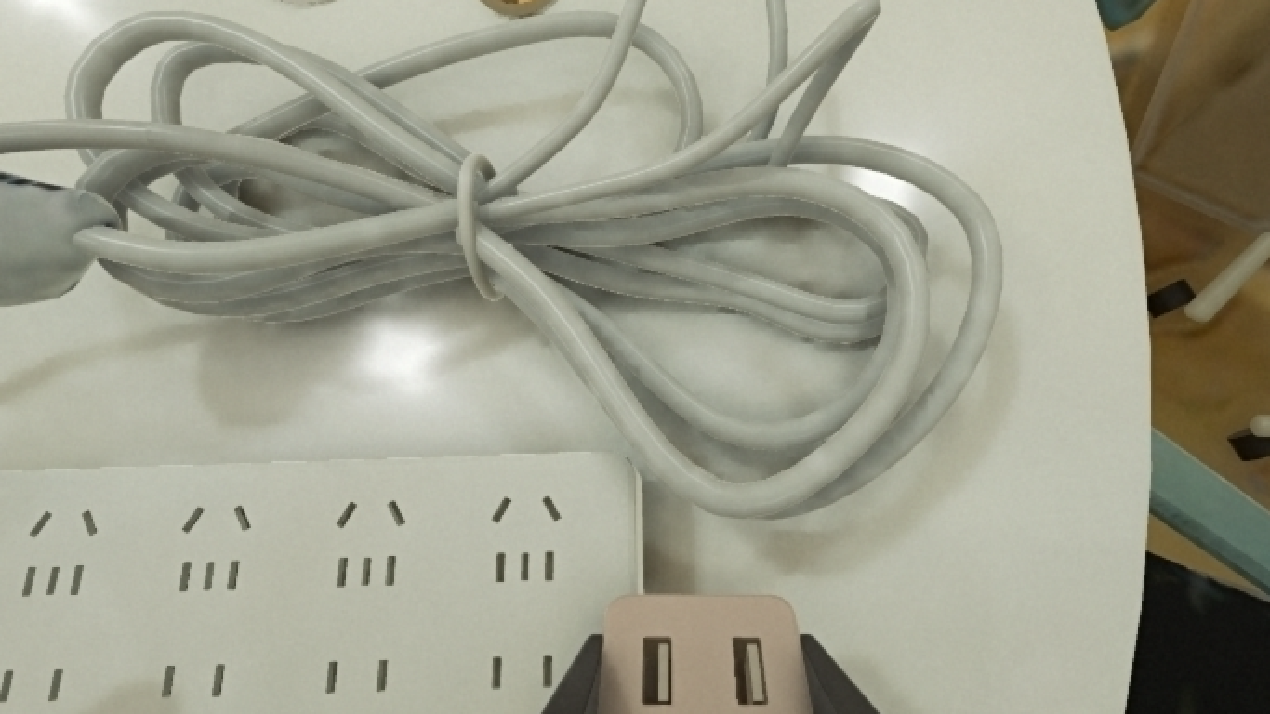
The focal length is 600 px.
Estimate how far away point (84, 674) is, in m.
0.149
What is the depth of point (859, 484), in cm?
15.3
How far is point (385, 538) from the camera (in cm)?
15.6
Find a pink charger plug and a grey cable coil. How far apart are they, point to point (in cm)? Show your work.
Pink charger plug: at (735, 711), depth ≈ 10.7 cm
Grey cable coil: at (186, 270), depth ≈ 15.1 cm
Gap in the image plane ≈ 16.0 cm
Depth gap = 15.1 - 10.7 = 4.4 cm
Distance = sqrt(gap in the image plane^2 + depth gap^2) = sqrt(16.0^2 + 4.4^2) = 16.6 cm
